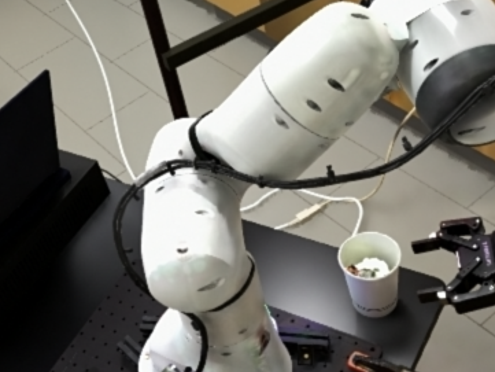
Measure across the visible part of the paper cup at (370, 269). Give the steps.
Real size ≈ 12.8 cm
Opposite edges: (370, 231), (370, 316)
Apparent size = 316 - 231 = 85 px
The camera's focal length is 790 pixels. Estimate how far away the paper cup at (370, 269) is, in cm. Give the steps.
Distance = focal length · real size / apparent size = 790 · 12.8 / 85 = 119.0 cm
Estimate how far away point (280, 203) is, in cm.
243.5
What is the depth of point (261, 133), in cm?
76.6
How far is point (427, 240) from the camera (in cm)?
116.2
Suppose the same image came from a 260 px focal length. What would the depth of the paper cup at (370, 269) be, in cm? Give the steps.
Distance = focal length · real size / apparent size = 260 · 12.8 / 85 = 39.2 cm
